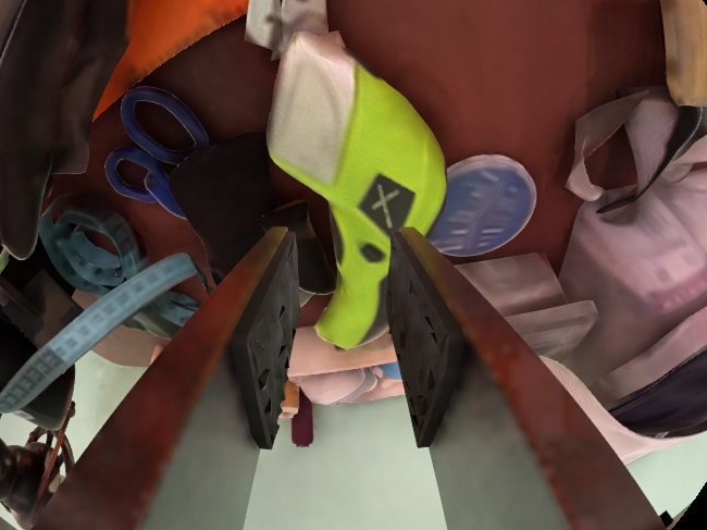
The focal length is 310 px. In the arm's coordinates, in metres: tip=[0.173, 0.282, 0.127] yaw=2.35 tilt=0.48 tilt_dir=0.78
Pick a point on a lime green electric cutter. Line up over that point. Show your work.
Lime green electric cutter: pixel (311, 122)
Going straight down, the gripper lands at: (342, 180)
Gap right in the image ≈ -0.011 m
Gap up in the image ≈ 0.022 m
Image right, in the arm's axes = (cos(yaw), sin(yaw)) = (cos(2.35), sin(2.35)) = (-0.703, 0.711)
Image up, in the arm's axes = (-sin(yaw), cos(yaw)) = (-0.711, -0.703)
Move = gap right * image right + gap up * image up = -0.011 * (-0.703, 0.711) + 0.022 * (-0.711, -0.703) = (-0.008, -0.023) m
New position = tip + move = (0.173, 0.282) + (-0.008, -0.023) = (0.165, 0.259) m
Length of the move = sqrt((-0.008)^2 + (-0.023)^2) = 0.024 m
Lined up before the move (within 0.02 m)? 0.024 >= 0.02, so no
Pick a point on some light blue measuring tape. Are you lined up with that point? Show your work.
Light blue measuring tape: pixel (50, 360)
Going straight down, the gripper lands at: (342, 180)
Gap right in the image ≈ -0.159 m
Gap up in the image ≈ -0.060 m
Image right, in the arm's axes = (cos(yaw), sin(yaw)) = (cos(2.35), sin(2.35)) = (-0.703, 0.711)
Image up, in the arm's axes = (-sin(yaw), cos(yaw)) = (-0.711, -0.703)
Move = gap right * image right + gap up * image up = -0.159 * (-0.703, 0.711) + (-0.060) * (-0.711, -0.703) = (0.154, -0.071) m
New position = tip + move = (0.173, 0.282) + (0.154, -0.071) = (0.327, 0.211) m
Length of the move = sqrt(0.154^2 + (-0.071)^2) = 0.170 m
Lined up (within 0.02 m)? 0.170 >= 0.02, so no
